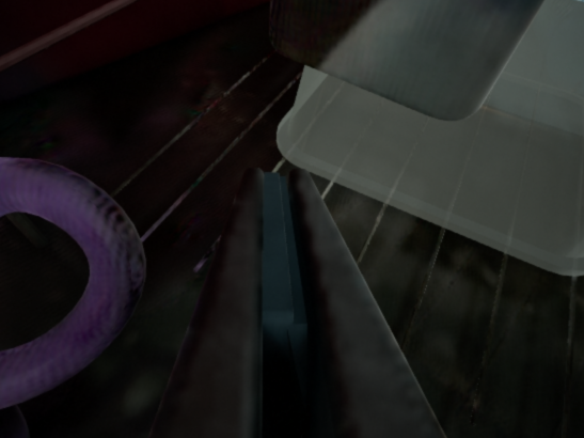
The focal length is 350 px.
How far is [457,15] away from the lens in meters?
0.104

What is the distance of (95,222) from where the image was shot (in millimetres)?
81

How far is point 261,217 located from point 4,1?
0.778ft

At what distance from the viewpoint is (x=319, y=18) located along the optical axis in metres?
0.127

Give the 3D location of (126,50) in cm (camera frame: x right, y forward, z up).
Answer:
(-12.0, 25.6, 12.2)

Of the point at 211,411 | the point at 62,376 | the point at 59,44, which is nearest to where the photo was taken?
the point at 211,411

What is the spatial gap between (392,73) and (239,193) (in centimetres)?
9.2

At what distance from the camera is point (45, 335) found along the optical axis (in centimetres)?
8.5

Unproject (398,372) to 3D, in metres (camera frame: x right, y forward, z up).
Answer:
(0.008, 0.027, -0.012)

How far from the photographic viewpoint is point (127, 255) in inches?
3.34

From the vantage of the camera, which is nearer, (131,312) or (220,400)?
(220,400)

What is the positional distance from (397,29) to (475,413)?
13.2 cm

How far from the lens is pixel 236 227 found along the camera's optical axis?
4.7 cm

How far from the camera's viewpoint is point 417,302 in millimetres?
146

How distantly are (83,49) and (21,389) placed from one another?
9.06 inches

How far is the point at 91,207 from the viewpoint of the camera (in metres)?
0.081

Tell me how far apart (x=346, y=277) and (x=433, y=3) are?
0.335ft

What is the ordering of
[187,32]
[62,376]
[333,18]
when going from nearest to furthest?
[62,376] < [333,18] < [187,32]

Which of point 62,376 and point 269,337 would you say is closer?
point 269,337

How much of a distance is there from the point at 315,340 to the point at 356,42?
11.9 cm

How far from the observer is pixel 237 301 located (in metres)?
0.034

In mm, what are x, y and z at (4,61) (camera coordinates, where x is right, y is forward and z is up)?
(-98, 119, 53)

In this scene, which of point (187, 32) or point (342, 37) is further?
point (187, 32)
